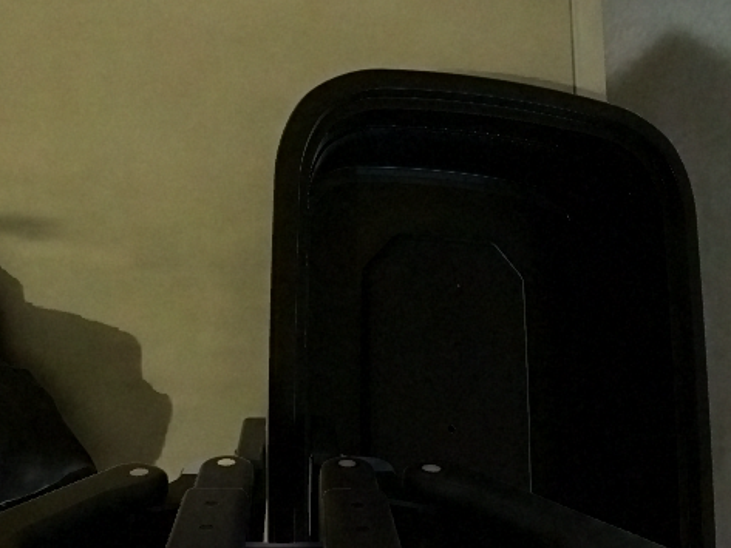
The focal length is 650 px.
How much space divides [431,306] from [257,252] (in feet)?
0.25

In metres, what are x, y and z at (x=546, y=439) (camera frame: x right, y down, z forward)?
(0.068, 0.063, 0.253)

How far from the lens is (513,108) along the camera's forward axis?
0.737 ft

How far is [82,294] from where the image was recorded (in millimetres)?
236

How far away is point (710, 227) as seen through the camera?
15.88 inches

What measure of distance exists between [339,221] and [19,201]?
0.391 feet

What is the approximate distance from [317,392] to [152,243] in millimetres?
90

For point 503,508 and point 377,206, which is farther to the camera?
point 377,206

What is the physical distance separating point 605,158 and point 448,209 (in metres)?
0.06

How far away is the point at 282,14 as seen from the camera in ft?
0.94

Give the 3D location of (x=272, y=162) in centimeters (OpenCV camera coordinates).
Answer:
(-3.9, -4.6, 27.4)

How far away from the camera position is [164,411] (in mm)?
241

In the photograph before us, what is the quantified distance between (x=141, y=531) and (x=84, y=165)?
0.16 meters

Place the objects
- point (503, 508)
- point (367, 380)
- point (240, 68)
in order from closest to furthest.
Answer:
point (503, 508)
point (367, 380)
point (240, 68)

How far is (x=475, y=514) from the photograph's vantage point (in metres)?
0.12

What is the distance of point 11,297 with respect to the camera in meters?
0.23

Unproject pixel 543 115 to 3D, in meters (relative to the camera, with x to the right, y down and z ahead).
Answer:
(0.057, -0.052, 0.229)

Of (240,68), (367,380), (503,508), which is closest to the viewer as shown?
(503,508)

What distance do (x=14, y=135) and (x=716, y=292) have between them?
14.52 inches

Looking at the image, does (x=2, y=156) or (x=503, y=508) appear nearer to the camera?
(x=503, y=508)

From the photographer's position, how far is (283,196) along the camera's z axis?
18.4cm

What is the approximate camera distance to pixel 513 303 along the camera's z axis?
25.4 centimetres
